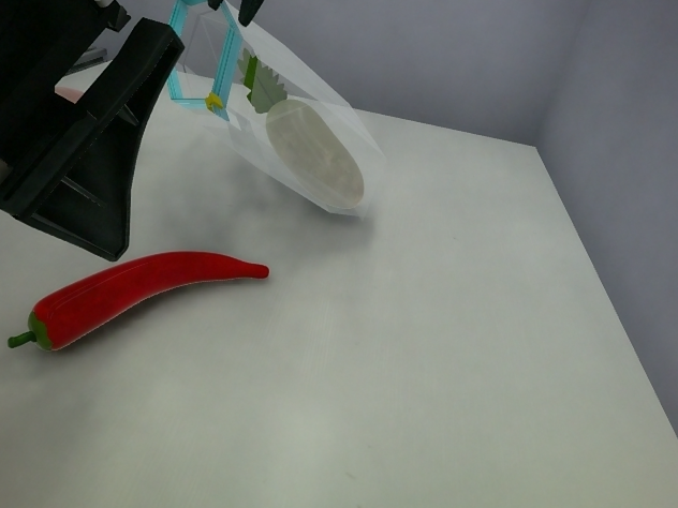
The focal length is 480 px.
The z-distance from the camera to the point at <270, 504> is 23.9 centimetres.
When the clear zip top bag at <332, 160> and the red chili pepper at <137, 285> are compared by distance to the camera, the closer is the red chili pepper.
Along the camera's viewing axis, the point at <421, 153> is 67.1 centimetres out.
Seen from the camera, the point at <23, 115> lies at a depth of 18.6 centimetres.
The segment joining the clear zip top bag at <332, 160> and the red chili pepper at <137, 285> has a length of 18.2 centimetres.
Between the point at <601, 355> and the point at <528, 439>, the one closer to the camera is the point at <528, 439>.
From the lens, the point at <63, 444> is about 24.7 centimetres away.
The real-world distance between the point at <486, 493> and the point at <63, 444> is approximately 22.6 centimetres.
